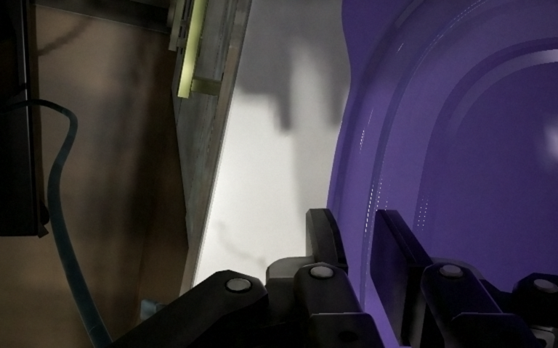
Between the point at (137, 255) and the point at (27, 159), the one closer to the camera is the point at (27, 159).
The estimated depth of the point at (132, 30) from the camera is 1.067 m.
From the lens, the point at (80, 126) is about 1.105 m away.
The camera depth at the point at (194, 41) is 0.349 m.
The photo places the point at (117, 59) at a depth of 1.078 m.
In this image, the depth of the point at (45, 262) is roughly 1.180 m.
In the real scene, the point at (194, 41) and the point at (45, 262) are separated by 0.969 m, point to point.
